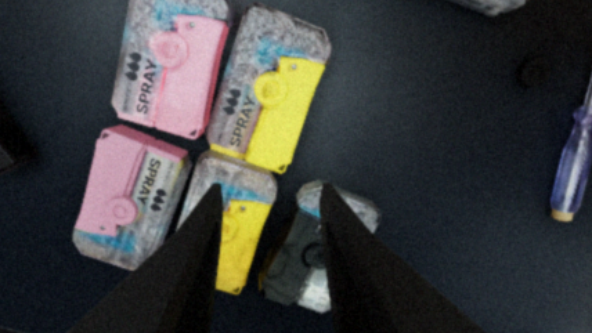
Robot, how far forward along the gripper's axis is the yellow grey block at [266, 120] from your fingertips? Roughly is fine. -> Close to 7 cm.
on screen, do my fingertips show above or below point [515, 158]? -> The fingertips appear below point [515, 158] in the image.
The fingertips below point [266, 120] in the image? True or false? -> True.
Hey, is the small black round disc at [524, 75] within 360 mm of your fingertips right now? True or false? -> true
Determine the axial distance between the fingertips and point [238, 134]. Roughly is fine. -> Approx. 6 cm.
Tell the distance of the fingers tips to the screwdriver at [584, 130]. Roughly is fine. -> roughly 23 cm
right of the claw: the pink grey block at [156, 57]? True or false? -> false
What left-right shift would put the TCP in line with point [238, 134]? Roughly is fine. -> That's 2 cm to the left.
